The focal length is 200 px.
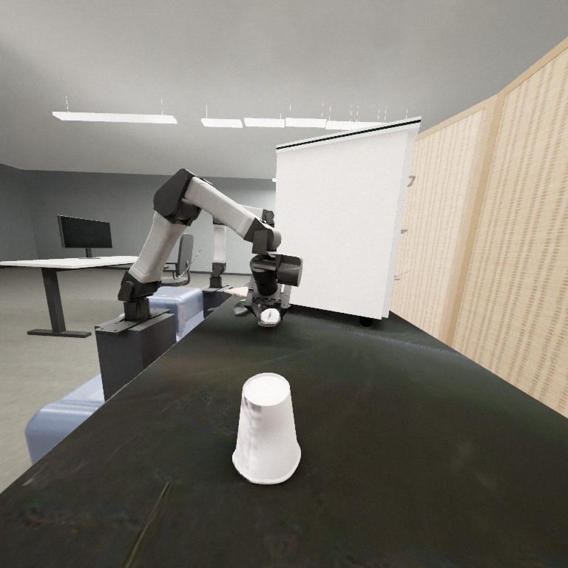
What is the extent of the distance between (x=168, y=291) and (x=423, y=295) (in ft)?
4.65

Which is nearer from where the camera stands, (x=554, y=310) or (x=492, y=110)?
(x=554, y=310)

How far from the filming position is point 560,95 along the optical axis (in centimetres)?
66.9

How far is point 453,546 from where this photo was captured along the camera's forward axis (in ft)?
0.53

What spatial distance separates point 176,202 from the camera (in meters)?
0.46

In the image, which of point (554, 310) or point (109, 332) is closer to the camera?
point (109, 332)

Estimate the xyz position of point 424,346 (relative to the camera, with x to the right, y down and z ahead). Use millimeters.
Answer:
(365, 162, 508)

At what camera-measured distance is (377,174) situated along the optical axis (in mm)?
536

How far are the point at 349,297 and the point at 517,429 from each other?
15.59 inches

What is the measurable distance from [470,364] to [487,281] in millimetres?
713

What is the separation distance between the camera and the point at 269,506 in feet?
0.59

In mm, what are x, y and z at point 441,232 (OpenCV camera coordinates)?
(902, -295, 1129)

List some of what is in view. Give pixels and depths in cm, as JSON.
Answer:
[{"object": "white computer mouse", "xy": [267, 316], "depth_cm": 59.3}, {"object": "white cabinet", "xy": [345, 257], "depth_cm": 60.3}]

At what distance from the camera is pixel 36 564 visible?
5.62 inches

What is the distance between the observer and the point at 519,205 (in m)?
0.78

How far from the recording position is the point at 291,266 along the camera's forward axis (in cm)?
44.2

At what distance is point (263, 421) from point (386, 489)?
14.3cm

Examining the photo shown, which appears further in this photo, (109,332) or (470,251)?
(470,251)
